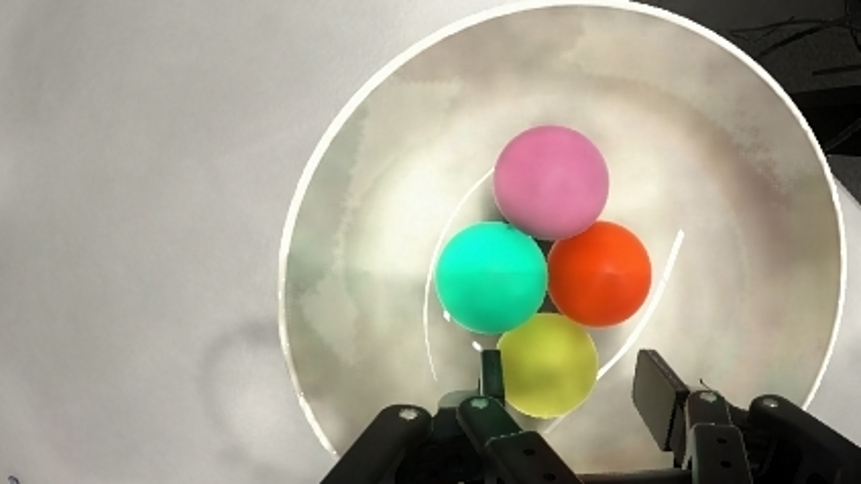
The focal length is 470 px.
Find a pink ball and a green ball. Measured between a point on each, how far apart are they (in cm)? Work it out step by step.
Pink ball: at (540, 194), depth ≈ 13.9 cm
Green ball: at (503, 281), depth ≈ 14.9 cm
Offset across the image ≈ 2.8 cm
Depth offset = 14.9 − 13.9 = 1.0 cm
Distance = √(offset across the image² + depth offset²) = √(2.8² + 1.0²) = 3.0 cm
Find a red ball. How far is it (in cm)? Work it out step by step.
Location: (613, 293)
Edges: (551, 300), (646, 252)
Size in pixels = √((646 − 551)² + (300 − 252)²) = 106 px
Physical size ≈ 3.8 cm
Distance from the camera = focal length × physical size / size in pixels = 470 × 3.8 / 106 = 16.8 cm
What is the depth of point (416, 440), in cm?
10.9
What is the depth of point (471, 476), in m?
0.12
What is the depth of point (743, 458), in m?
0.09
